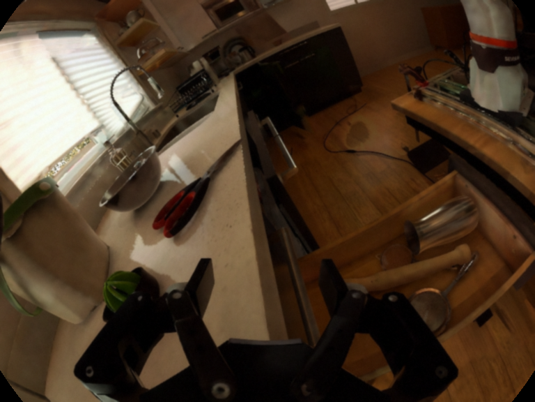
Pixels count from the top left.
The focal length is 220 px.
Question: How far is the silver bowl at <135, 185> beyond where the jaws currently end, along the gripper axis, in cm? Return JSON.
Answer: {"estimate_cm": 25.3}

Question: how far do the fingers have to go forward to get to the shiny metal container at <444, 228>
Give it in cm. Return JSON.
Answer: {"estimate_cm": 15.5}

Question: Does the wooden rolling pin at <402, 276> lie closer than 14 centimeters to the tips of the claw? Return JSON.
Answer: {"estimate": false}

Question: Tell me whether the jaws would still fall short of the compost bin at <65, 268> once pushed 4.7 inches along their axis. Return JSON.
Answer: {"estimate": false}

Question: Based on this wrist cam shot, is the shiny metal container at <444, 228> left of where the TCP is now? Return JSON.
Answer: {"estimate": false}

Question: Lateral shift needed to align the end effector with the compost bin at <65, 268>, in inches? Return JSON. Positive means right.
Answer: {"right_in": -12.2}

